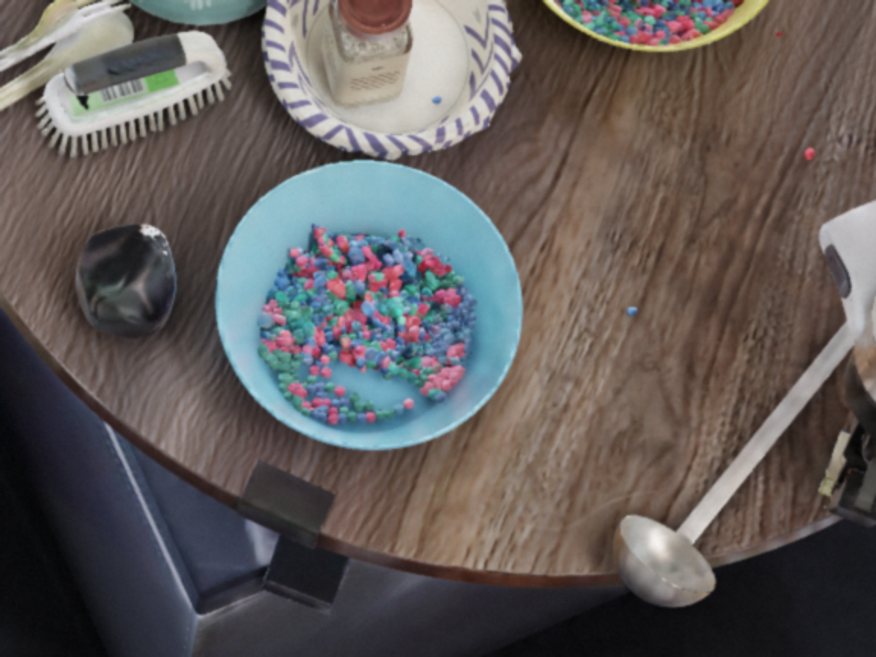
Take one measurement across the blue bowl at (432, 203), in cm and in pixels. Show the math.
Physical size ≈ 17.6 cm
Opposite edges: (215, 305), (522, 305)
Apparent size = 522 − 215 = 307 px
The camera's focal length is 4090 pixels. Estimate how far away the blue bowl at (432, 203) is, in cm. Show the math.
Distance = focal length × physical size ÷ apparent size = 4090 × 17.6 ÷ 307 = 234.5 cm
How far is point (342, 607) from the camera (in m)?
2.973
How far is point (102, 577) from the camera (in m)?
3.173
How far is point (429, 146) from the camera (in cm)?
240.6
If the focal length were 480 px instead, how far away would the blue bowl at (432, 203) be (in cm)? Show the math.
Distance = focal length × physical size ÷ apparent size = 480 × 17.6 ÷ 307 = 27.5 cm
